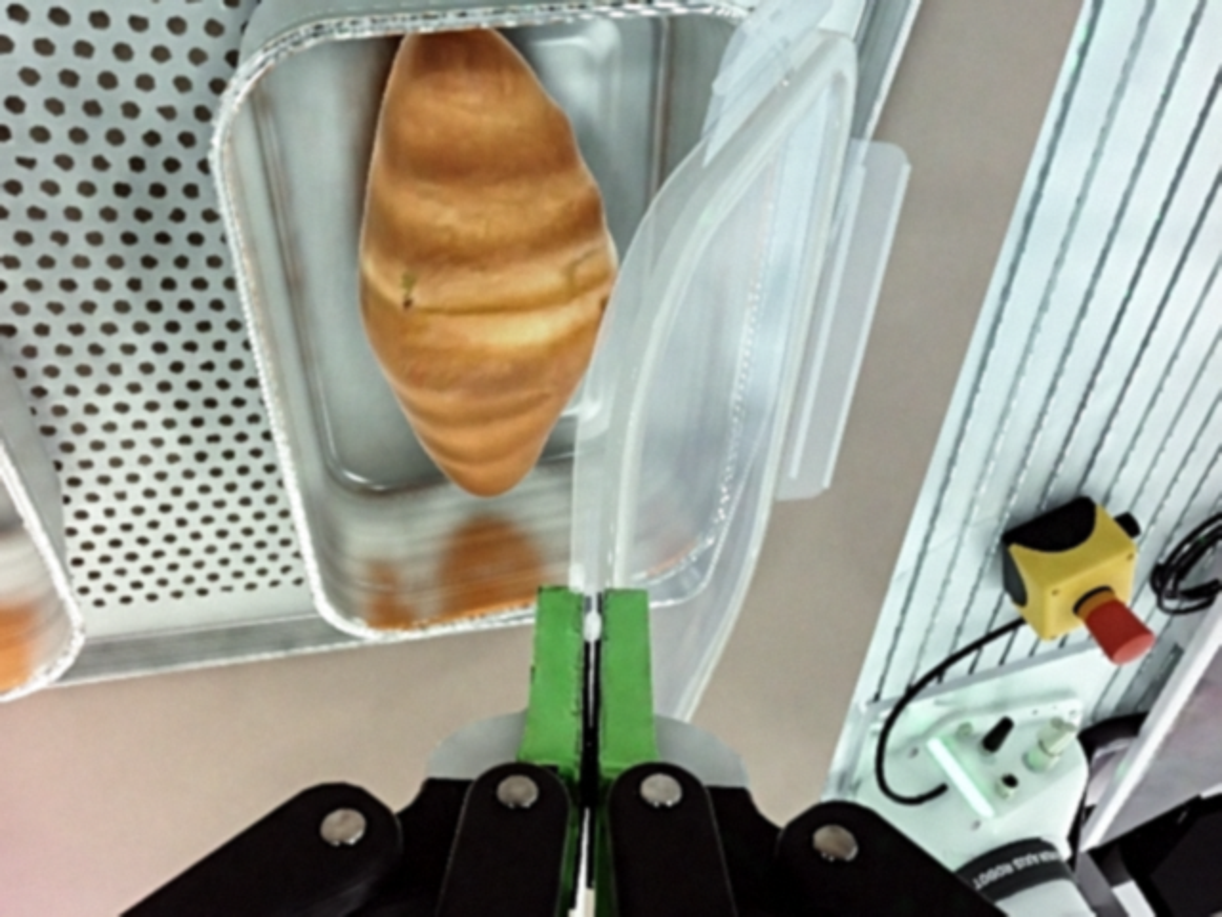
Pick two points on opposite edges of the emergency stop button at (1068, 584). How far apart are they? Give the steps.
True size ≈ 8.9 cm
Opposite edges: (1006, 593), (1133, 576)
Apparent size = √((1133 − 1006)² + (593 − 576)²) = 128 px
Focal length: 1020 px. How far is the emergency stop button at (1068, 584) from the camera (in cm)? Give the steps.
Depth = focal length × true size ÷ apparent size = 1020 × 8.9 ÷ 128 = 70.9 cm
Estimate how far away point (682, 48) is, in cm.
26.8
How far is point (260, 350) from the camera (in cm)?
23.0
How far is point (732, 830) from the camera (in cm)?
11.7
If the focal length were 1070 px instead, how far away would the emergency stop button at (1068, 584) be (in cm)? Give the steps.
Depth = focal length × true size ÷ apparent size = 1070 × 8.9 ÷ 128 = 74.4 cm
